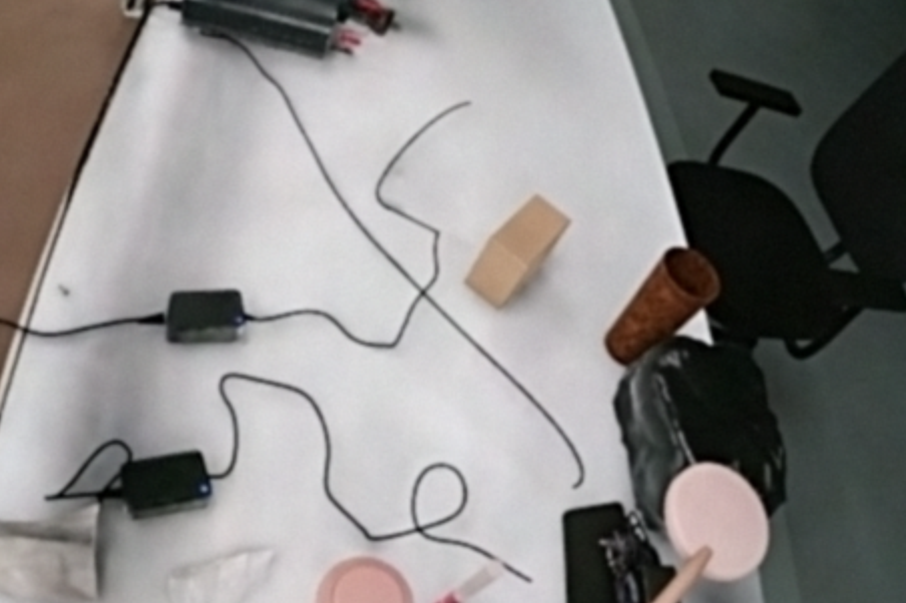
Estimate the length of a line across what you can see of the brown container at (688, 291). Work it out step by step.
Physical size ≈ 7.2 cm
Edges: (638, 288), (679, 329)
Size in pixels = √((679 - 638)² + (329 - 288)²) = 58 px
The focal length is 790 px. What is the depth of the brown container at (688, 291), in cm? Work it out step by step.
Distance from the camera = focal length × physical size / size in pixels = 790 × 7.2 / 58 = 98.1 cm
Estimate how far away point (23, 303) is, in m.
0.80
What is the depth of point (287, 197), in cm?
101.1
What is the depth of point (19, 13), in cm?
106.5
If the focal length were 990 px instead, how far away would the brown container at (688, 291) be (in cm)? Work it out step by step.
Distance from the camera = focal length × physical size / size in pixels = 990 × 7.2 / 58 = 122.9 cm
